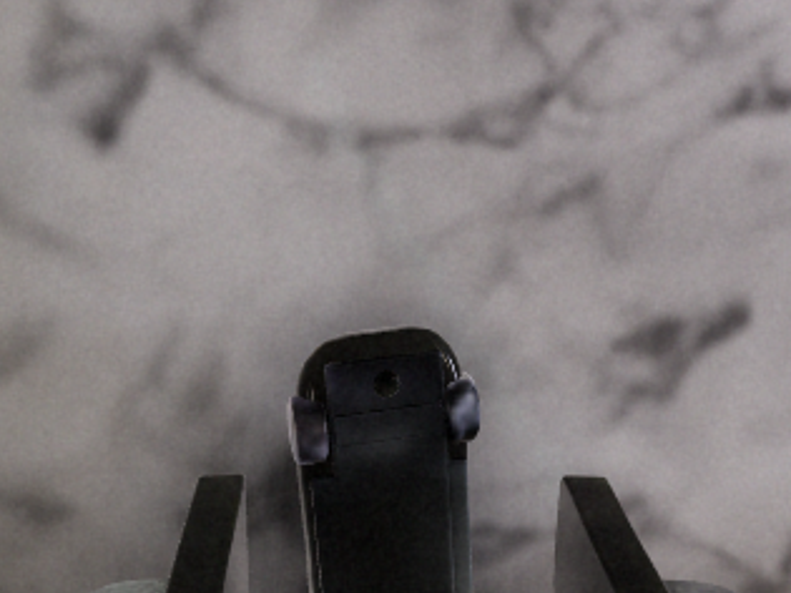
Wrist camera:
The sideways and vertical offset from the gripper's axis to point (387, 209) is 0.0 inches left and 1.8 inches up.
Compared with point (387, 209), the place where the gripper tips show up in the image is lower.
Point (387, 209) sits 7.2 inches from the camera.
